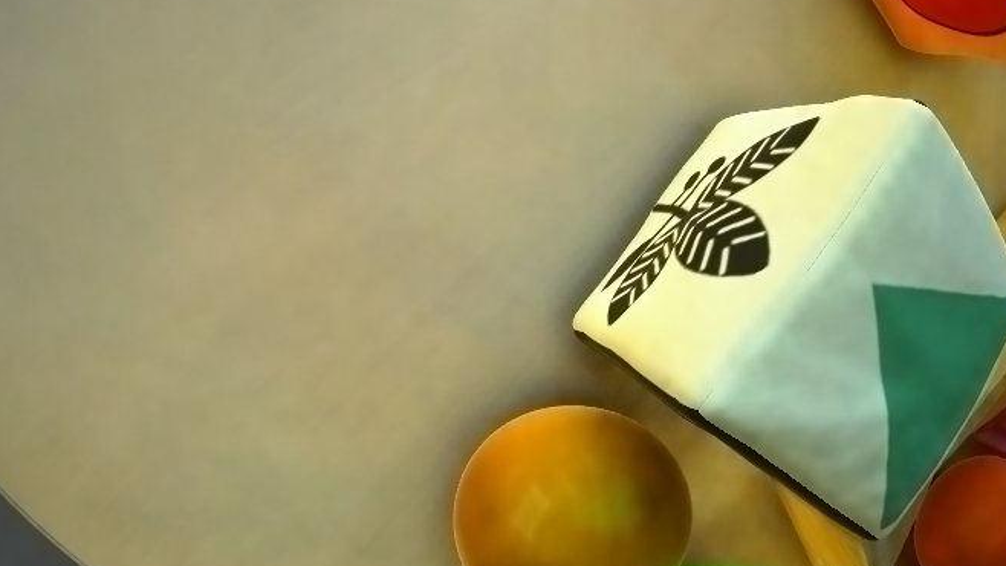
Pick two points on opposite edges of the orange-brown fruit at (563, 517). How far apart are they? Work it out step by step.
Physical size ~ 6.0 cm
Edge pixels: (454, 517), (692, 517)
Size in the image = 692 - 454 = 238 px
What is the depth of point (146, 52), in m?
0.107
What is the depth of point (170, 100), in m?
0.114
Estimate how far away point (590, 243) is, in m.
0.166
